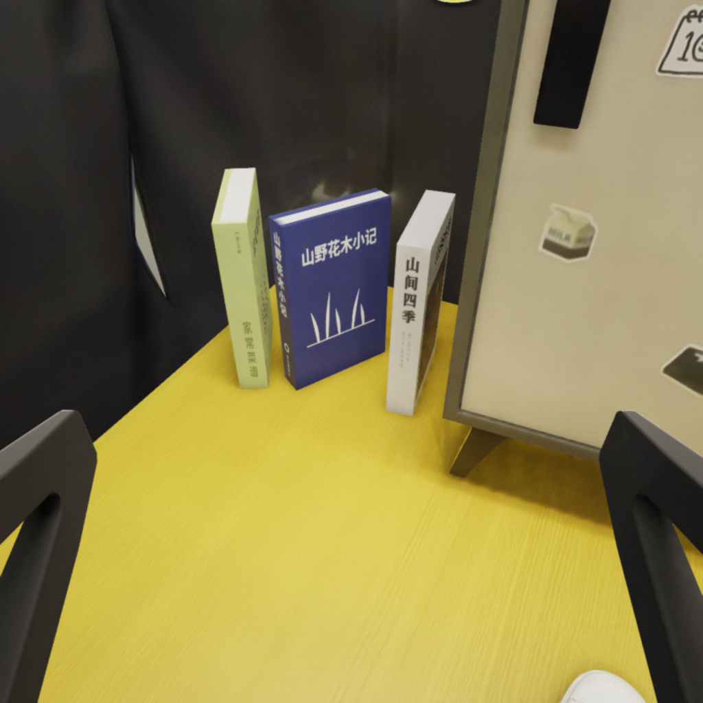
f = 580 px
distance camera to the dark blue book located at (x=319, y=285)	29.4 inches
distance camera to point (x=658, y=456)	3.7 inches
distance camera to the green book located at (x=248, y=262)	27.5 inches
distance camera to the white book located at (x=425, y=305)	26.5 inches
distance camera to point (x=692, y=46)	14.1 inches
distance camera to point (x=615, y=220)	17.3 inches
